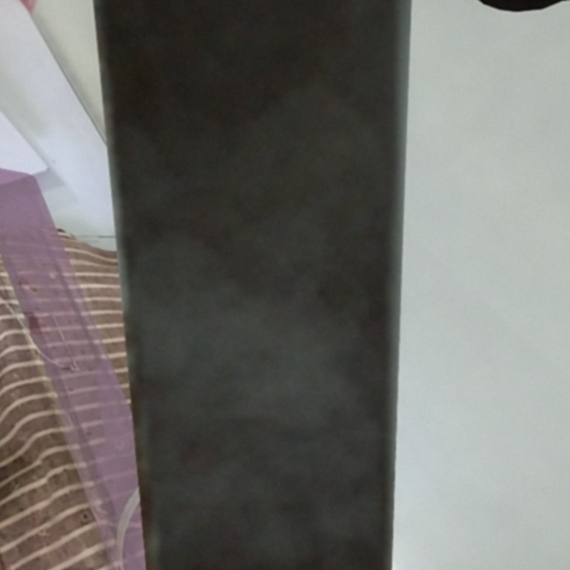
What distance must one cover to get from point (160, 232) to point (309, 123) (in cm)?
1.3

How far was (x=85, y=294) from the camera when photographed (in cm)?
25.5

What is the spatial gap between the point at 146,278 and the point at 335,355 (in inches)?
0.64

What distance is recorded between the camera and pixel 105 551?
16.2 centimetres

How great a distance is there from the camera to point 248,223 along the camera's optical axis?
0.120ft

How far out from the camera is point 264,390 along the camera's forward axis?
36 millimetres

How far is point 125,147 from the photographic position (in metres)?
0.036

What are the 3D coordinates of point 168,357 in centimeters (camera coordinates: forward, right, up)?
(3.6, -1.0, -0.7)

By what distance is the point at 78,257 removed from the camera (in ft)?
0.901

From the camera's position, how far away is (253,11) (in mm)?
37

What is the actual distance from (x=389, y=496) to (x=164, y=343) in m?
0.023

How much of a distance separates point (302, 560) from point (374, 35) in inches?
1.62

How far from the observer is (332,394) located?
0.036m

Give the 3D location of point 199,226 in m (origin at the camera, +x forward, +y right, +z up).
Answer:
(0.036, -0.007, 0.004)

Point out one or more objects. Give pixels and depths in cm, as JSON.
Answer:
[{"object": "clear purple ruler", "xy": [36, 259], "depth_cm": 24.8}]
